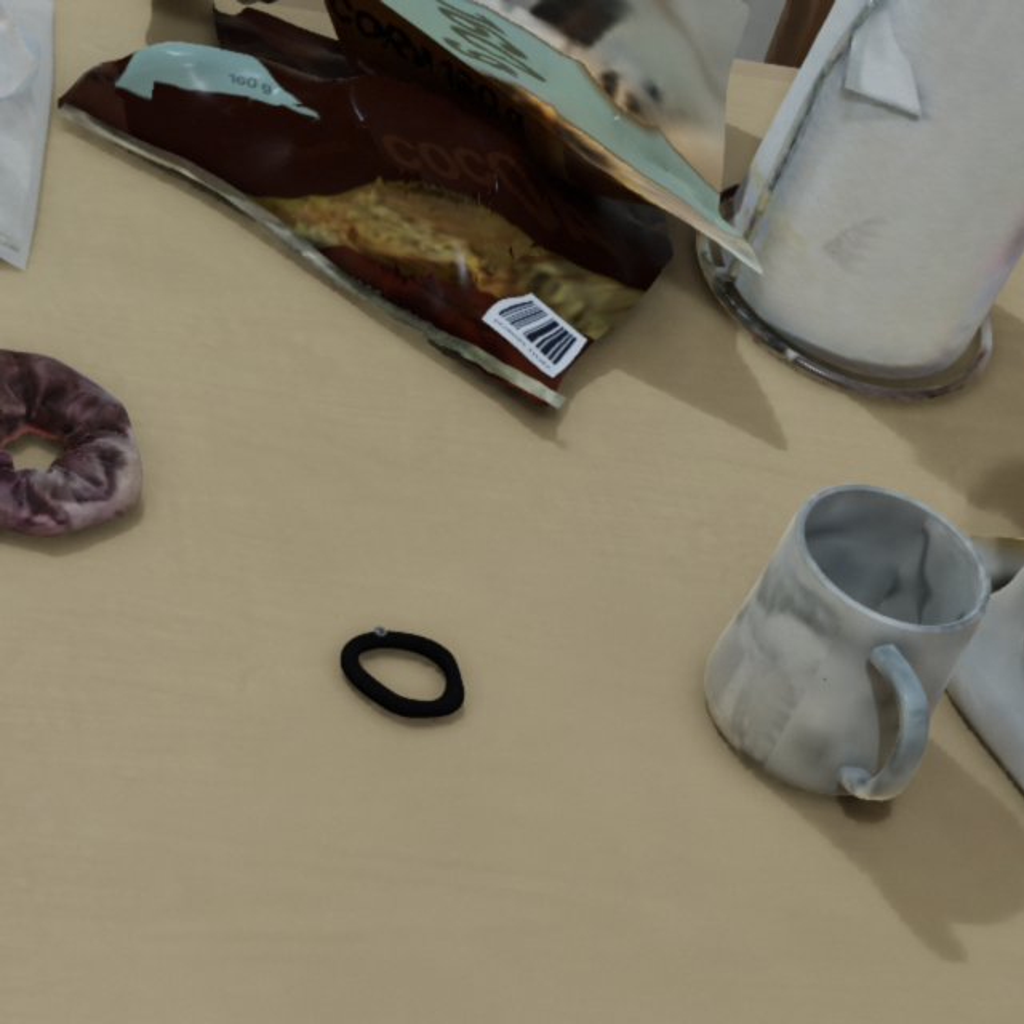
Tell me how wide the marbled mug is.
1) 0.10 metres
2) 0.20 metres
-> 1
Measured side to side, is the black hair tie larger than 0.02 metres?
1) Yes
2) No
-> 1
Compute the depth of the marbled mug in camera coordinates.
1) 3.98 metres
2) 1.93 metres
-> 2
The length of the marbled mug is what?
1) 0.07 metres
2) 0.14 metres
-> 2
